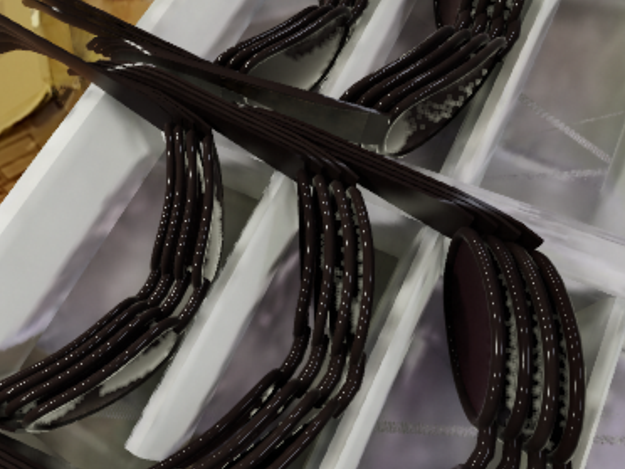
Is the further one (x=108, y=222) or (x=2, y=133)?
(x=2, y=133)

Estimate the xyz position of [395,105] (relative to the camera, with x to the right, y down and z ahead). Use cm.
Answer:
(3.1, -5.0, 19.0)

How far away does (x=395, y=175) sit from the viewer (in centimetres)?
16.8

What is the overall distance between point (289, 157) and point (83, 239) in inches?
4.36

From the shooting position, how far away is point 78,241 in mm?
208

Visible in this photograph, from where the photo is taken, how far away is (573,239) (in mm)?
173

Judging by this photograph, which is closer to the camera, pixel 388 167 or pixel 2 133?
pixel 388 167

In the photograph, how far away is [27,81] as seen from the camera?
628 millimetres

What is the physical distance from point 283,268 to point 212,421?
0.239ft

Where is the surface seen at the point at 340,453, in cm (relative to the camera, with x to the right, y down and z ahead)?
(0.9, 7.2, 14.9)

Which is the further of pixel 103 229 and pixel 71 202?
pixel 103 229

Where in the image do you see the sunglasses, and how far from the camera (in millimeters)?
(419, 113), 193 millimeters

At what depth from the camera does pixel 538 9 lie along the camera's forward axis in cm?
22.5

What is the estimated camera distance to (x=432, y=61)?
19.1 centimetres

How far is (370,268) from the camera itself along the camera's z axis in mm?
154

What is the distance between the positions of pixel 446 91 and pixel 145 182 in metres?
0.15

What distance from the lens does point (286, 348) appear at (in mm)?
194

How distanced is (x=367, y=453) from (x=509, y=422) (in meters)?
0.06
